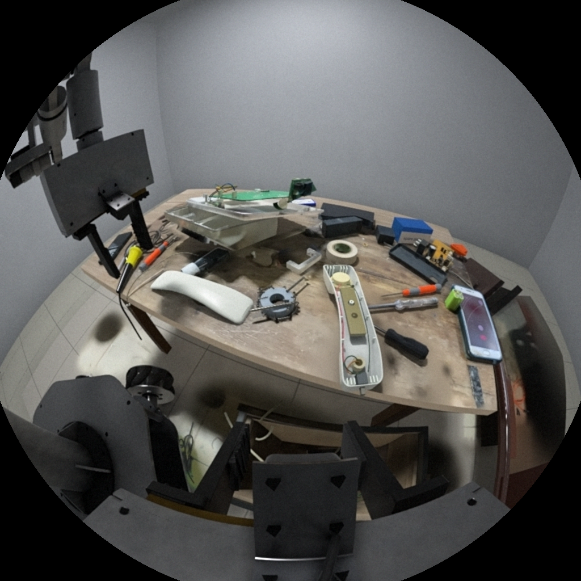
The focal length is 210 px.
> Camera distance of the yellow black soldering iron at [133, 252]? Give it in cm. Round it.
39 centimetres
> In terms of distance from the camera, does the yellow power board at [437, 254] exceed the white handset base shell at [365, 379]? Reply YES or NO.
YES
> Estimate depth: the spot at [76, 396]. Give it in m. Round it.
0.32 metres
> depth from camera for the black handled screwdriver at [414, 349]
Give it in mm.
240 millimetres
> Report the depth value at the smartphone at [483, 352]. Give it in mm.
231 millimetres
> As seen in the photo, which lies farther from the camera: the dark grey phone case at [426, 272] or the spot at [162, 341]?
the spot at [162, 341]
